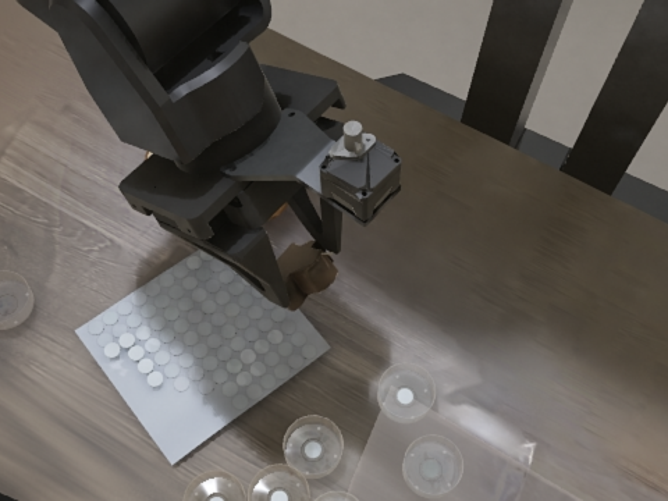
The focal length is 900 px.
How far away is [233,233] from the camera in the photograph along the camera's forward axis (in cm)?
42.9

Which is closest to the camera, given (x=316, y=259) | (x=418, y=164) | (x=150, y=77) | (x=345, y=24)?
(x=150, y=77)

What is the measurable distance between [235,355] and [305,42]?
3.759ft

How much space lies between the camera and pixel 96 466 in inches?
22.13

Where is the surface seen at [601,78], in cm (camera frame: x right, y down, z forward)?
(49.0, -31.4, 163.6)

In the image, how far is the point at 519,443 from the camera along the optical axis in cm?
57.6

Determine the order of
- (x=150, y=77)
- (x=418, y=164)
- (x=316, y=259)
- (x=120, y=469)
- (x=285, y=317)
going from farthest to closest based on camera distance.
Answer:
(x=418, y=164) → (x=285, y=317) → (x=120, y=469) → (x=316, y=259) → (x=150, y=77)

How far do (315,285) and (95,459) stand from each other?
0.629ft

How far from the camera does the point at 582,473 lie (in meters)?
0.57

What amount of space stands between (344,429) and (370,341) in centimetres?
6.2

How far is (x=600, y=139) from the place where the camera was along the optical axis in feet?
2.27

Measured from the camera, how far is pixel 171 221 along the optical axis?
0.44m

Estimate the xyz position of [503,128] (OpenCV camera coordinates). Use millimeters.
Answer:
(139, -100, 740)

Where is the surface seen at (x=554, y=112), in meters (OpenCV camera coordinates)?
(0.393, -0.247, 1.599)

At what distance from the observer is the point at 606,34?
66.26 inches

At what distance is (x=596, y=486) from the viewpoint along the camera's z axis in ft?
1.85

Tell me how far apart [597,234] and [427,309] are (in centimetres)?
14.0

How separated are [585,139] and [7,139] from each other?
1.426 feet

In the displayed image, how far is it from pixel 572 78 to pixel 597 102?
1024 mm

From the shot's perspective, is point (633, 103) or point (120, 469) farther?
point (633, 103)

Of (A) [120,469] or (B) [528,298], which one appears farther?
(B) [528,298]

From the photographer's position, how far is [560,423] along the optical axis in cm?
58.3

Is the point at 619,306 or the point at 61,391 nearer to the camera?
the point at 61,391
